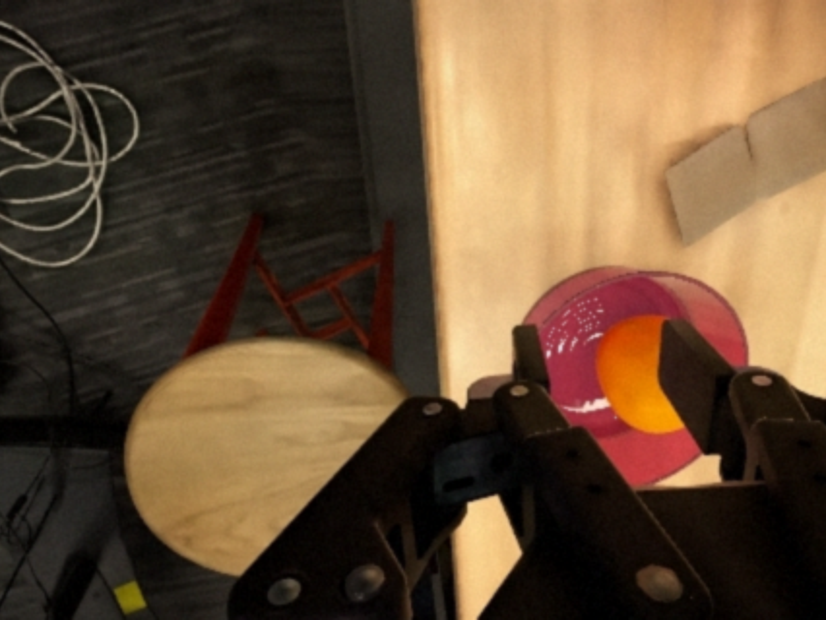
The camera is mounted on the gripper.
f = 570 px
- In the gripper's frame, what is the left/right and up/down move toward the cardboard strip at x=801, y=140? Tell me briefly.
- Just 12.8 centimeters right and 4.7 centimeters up.
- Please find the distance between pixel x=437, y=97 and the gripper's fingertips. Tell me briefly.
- About 14.3 centimeters.
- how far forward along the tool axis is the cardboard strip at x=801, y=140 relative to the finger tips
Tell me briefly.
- Approx. 14.4 centimeters.
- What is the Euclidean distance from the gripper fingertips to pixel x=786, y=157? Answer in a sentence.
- I'd put it at 19.2 centimeters.
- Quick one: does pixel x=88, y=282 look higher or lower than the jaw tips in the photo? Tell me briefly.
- Pixel x=88, y=282 is higher in the photo.
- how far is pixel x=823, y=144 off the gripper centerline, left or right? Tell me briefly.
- About 14.1 centimeters right, I think.
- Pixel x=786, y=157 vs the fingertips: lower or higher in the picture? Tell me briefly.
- In the picture, pixel x=786, y=157 appears higher than the fingertips.
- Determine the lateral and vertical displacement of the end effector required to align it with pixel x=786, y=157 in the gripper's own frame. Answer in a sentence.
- You'd move 12.2 centimeters right and 3.9 centimeters up.
